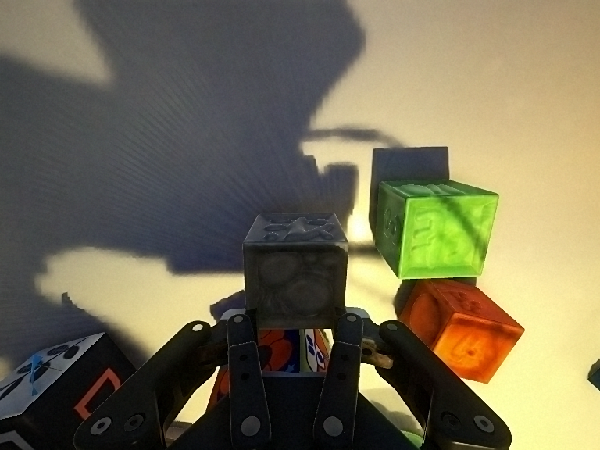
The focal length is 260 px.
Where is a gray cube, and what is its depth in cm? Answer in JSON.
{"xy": [291, 285], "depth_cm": 14.0}
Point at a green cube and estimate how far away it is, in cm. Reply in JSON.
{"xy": [458, 221], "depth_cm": 15.7}
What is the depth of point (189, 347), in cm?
11.5
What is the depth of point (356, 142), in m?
0.191
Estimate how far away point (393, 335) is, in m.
0.120
